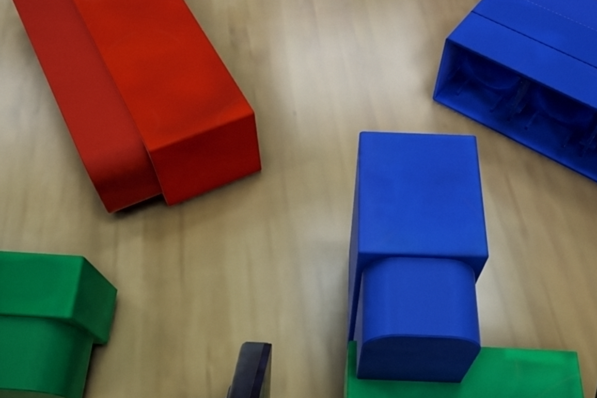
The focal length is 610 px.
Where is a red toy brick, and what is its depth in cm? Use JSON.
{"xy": [141, 112], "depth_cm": 20.5}
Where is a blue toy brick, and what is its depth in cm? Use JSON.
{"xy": [425, 184], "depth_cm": 15.3}
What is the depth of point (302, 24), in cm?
27.4
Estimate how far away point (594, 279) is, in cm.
21.4
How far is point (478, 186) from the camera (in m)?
0.153
